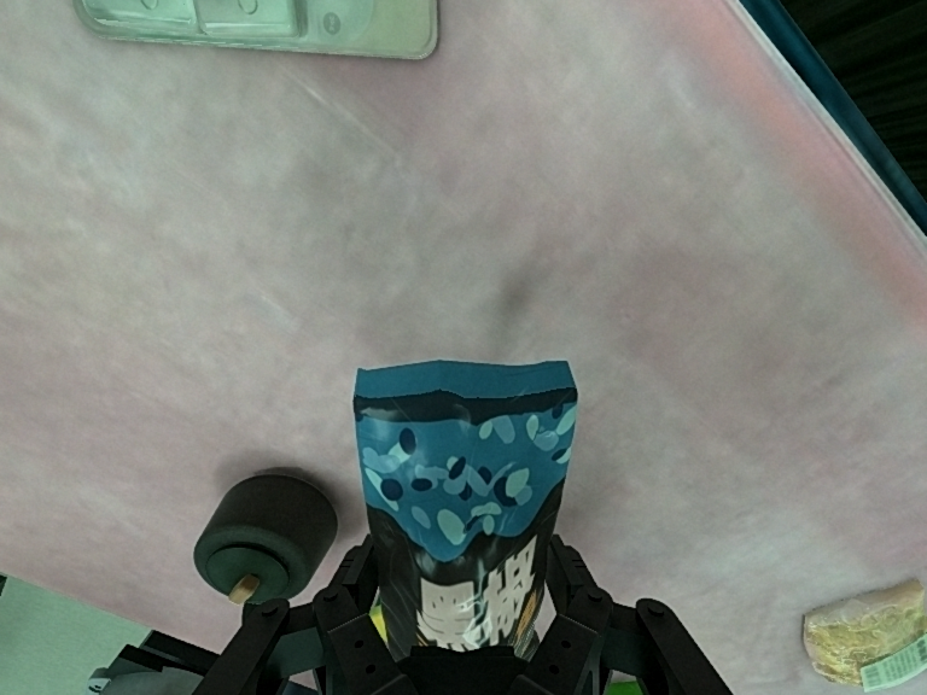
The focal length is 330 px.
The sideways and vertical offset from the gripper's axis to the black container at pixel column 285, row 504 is 13.6 cm left and 2.0 cm down.
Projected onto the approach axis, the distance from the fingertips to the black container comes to 8.7 cm.
